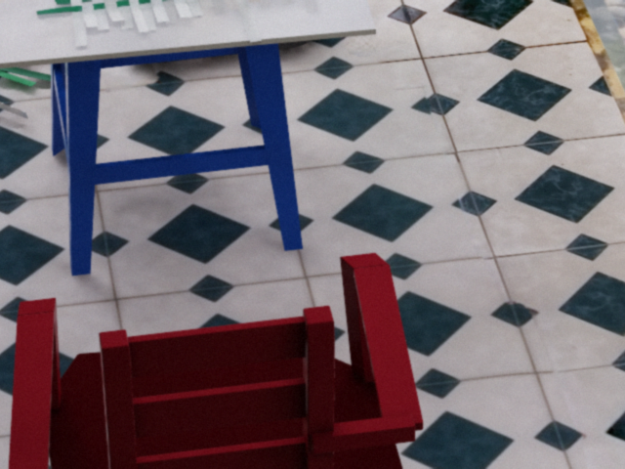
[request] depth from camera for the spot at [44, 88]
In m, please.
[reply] 4.94 m
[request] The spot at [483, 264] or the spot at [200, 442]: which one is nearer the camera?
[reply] the spot at [200, 442]
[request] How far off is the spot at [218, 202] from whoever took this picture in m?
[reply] 4.65 m
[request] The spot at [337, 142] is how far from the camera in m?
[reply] 4.79 m
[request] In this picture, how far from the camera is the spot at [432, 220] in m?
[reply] 4.59 m
